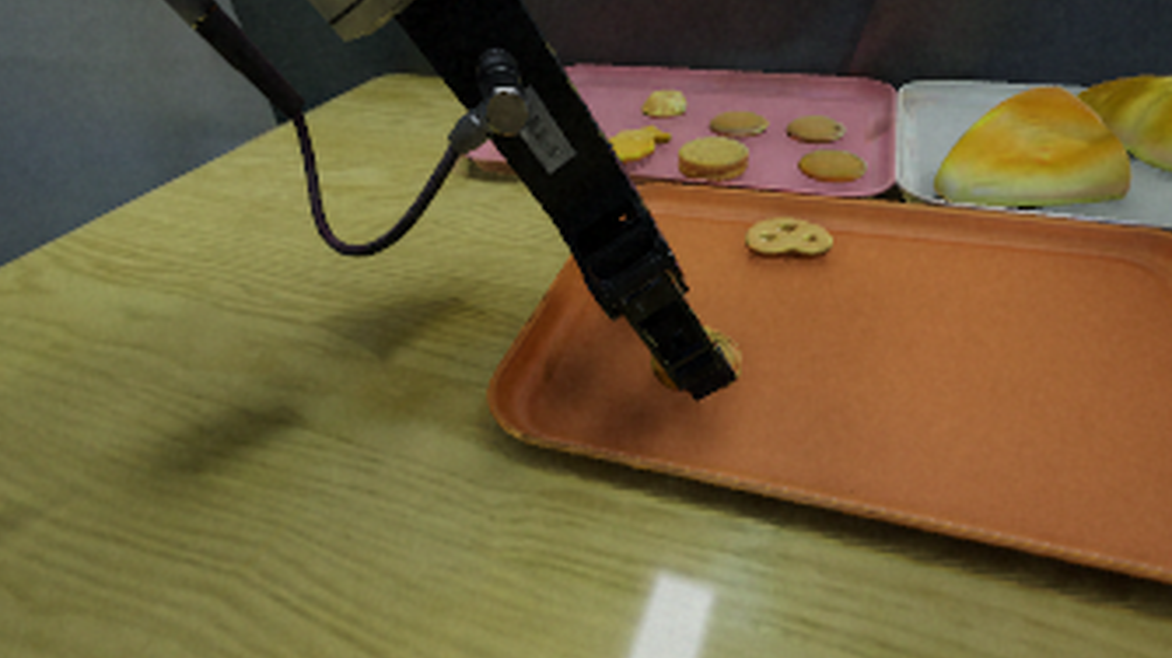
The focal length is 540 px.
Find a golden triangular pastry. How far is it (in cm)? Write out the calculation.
Position in the image: (1026, 145)
Endpoints: (1033, 87), (1033, 205)
Size in pixels = 205 - 87 = 118 px
True size ~ 7.2 cm
Distance = focal length * true size / size in pixels = 540 * 7.2 / 118 = 32.9 cm
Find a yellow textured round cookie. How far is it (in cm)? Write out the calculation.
Position in the image: (694, 159)
Endpoints: (679, 159), (748, 159)
Size in pixels = 748 - 679 = 69 px
True size ~ 4.6 cm
Distance = focal length * true size / size in pixels = 540 * 4.6 / 69 = 36.0 cm
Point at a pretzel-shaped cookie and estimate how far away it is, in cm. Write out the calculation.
Position in the image: (809, 236)
Endpoints: (745, 238), (828, 238)
Size in pixels = 828 - 745 = 83 px
True size ~ 4.5 cm
Distance = focal length * true size / size in pixels = 540 * 4.5 / 83 = 29.3 cm
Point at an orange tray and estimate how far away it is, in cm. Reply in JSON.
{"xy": [921, 411], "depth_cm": 22.0}
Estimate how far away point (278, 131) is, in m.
0.495
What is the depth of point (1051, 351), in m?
0.239
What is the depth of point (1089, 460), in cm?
19.9
